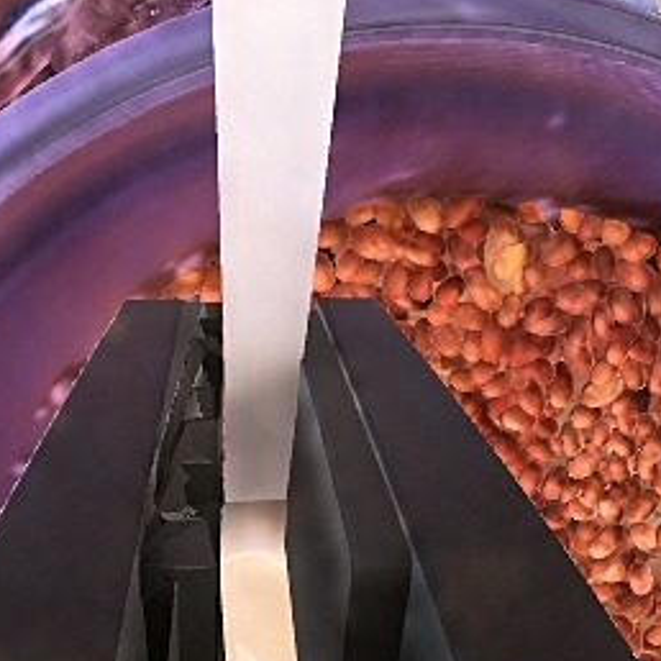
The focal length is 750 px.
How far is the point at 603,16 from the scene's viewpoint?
116 mm

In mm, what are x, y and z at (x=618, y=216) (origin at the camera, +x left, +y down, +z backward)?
(-73, -31, -182)

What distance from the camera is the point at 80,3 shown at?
0.589 ft

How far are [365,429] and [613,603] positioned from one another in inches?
9.00

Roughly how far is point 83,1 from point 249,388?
0.158m

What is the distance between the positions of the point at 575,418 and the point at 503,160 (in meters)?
0.086

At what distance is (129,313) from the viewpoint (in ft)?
0.233

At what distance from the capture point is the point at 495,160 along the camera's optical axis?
16.8 centimetres

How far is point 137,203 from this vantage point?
0.146 meters

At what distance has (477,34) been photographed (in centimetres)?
11.6

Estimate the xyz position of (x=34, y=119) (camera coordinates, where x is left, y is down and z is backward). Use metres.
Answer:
(0.044, -0.035, -0.108)

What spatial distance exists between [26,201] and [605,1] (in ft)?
0.344

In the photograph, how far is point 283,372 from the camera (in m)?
0.064

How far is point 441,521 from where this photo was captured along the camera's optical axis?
0.122 ft

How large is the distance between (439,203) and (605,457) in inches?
3.65

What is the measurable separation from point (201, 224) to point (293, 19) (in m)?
0.133

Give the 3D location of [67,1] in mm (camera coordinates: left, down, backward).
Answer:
(64, -89, -178)

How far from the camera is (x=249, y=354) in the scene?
6.2cm
